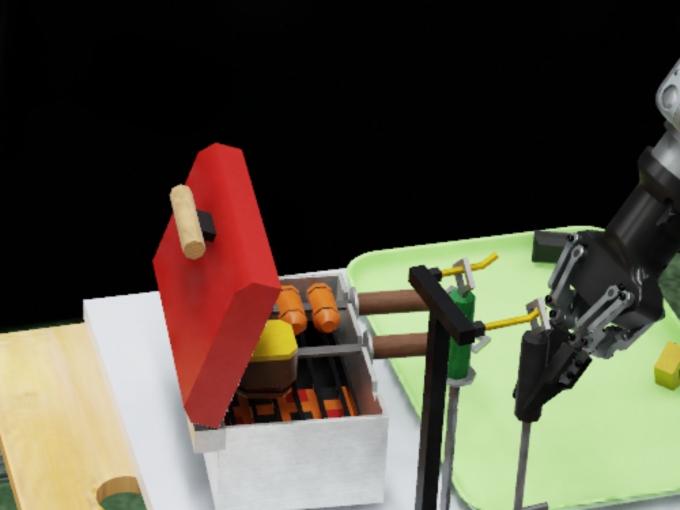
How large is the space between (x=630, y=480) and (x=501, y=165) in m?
1.275

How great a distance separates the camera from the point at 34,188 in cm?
299.7

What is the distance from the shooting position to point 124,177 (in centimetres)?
302.4

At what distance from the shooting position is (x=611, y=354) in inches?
65.35

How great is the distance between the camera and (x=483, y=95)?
307.2 centimetres

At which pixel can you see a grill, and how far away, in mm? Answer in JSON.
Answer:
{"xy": [318, 420], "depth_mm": 1828}

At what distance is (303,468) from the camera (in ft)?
6.064

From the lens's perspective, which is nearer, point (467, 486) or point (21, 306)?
point (467, 486)

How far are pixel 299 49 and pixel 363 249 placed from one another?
0.350 m

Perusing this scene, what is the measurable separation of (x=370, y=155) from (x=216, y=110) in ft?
0.723

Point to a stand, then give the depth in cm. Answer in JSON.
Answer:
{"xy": [445, 306], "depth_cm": 165.4}

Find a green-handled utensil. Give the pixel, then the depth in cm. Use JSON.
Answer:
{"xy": [464, 376], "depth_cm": 174.7}

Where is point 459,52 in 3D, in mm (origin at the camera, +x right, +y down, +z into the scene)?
(149, -253, 3031)

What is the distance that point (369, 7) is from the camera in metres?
2.943

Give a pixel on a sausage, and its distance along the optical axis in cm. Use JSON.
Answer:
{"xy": [323, 302], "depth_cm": 195.8}

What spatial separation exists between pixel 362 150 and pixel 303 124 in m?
0.091

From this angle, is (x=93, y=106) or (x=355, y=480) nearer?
(x=355, y=480)

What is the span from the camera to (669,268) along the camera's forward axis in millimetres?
3319

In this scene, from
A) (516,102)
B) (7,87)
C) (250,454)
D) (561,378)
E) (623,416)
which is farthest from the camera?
(516,102)

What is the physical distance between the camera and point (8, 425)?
1987 millimetres

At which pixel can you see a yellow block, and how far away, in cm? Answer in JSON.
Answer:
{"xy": [668, 376], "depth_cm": 201.4}

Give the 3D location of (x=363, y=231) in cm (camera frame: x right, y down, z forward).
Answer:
(3.1, -3.0, 318.6)
